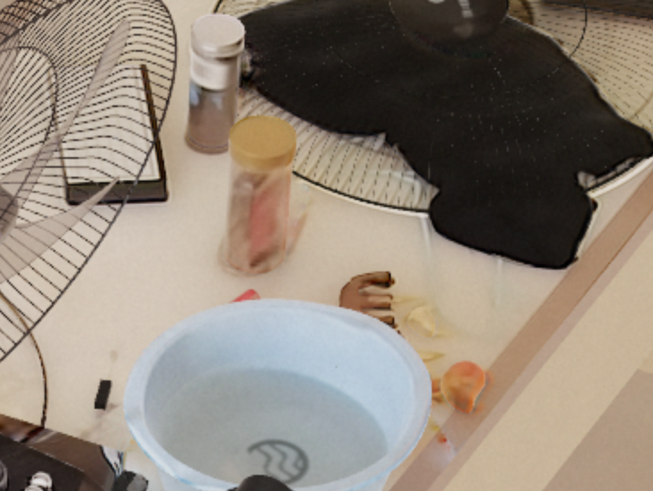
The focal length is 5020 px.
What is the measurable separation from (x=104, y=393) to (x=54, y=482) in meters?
0.193

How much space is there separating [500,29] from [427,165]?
243 mm

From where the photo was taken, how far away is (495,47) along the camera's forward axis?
17.210ft

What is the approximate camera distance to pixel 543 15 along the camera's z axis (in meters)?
5.192

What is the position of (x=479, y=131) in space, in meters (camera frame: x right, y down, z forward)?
(0.156, -0.117, 5.138)

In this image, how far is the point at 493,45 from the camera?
5248mm

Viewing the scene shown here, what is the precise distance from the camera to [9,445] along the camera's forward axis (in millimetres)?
4655

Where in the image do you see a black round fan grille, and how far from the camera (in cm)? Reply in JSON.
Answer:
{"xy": [441, 6], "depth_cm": 518.4}

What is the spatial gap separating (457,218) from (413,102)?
18.0 cm

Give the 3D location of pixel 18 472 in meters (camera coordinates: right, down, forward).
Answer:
(-0.284, 0.209, 4.635)

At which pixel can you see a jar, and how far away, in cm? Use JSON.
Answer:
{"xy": [259, 195], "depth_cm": 490.5}

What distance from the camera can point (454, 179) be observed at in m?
5.078

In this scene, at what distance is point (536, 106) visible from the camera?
16.978 feet

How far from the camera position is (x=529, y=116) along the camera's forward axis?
5.159 m

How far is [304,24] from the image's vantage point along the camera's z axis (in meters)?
5.254

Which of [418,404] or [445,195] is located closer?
[418,404]

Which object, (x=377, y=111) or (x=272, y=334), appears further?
(x=377, y=111)

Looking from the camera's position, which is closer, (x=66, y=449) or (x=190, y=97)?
(x=66, y=449)

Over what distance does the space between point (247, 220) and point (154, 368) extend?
27.8 cm
